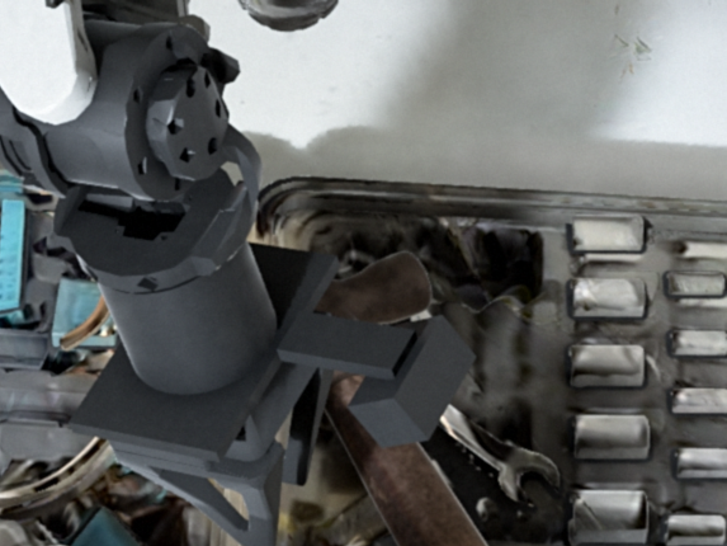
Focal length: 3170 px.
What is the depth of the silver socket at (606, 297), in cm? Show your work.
True span ≈ 3.1 cm
Endpoints: (573, 297), (644, 297)
Apparent span = 644 - 573 = 71 px
Depth = focal length * true span / apparent span = 3170 * 3.1 / 71 = 138.4 cm
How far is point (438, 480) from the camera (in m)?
1.304
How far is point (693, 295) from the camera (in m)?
1.393
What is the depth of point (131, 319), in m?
1.155
